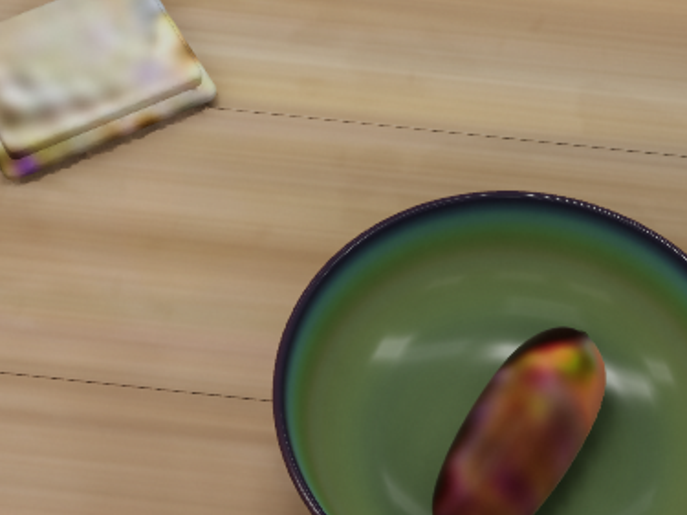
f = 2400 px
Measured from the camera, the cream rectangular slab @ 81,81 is 109.9 cm away.
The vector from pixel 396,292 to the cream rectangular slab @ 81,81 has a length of 19.4 cm.
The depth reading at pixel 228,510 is 100.4 cm.
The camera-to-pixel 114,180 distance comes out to 109.4 cm.
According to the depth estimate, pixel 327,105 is 112.2 cm from the camera.
